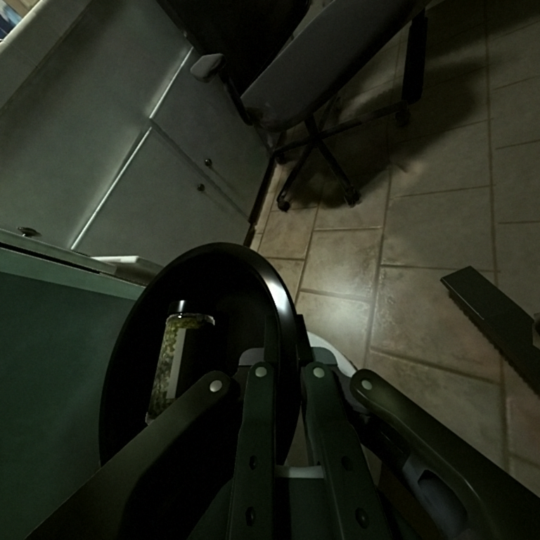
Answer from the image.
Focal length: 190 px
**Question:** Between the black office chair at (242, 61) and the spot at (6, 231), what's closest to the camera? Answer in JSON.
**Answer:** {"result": "spot at (6, 231)"}

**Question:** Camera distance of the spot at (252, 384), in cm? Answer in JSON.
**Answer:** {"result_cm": 7.4}

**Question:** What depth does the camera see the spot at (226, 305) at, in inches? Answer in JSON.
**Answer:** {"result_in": 7.7}

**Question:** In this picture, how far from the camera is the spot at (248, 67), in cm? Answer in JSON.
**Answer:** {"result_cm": 76.4}

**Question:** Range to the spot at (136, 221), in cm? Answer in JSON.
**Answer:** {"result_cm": 63.5}

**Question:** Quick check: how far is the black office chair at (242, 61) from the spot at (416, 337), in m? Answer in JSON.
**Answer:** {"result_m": 1.199}

